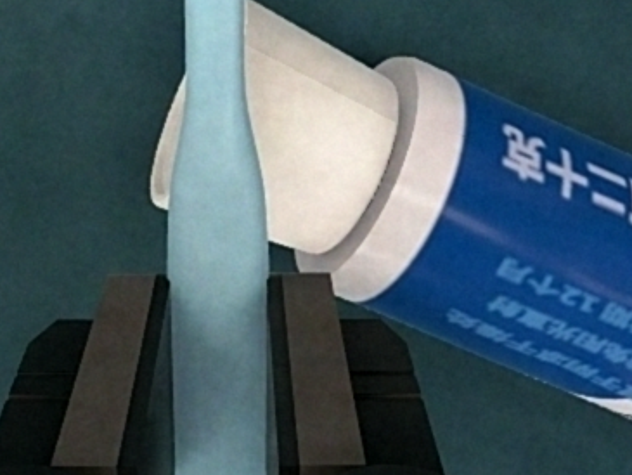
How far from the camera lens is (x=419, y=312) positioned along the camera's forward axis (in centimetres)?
15.9

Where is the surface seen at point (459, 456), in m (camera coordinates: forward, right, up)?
(0.214, 0.027, -0.041)

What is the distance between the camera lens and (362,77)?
0.153 metres

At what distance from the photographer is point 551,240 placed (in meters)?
0.153

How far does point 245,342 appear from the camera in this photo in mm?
115

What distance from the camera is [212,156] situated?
0.108 meters

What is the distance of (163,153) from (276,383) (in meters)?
0.076

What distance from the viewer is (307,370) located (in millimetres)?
99

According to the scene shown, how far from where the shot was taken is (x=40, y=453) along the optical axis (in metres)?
0.093

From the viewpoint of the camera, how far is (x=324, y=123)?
14.6cm

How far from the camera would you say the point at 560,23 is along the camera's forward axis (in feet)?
0.597

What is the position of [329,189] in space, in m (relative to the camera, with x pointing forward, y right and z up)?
(0.149, 0.002, 0.006)

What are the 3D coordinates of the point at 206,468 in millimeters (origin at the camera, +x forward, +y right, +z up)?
(121, -12, -25)
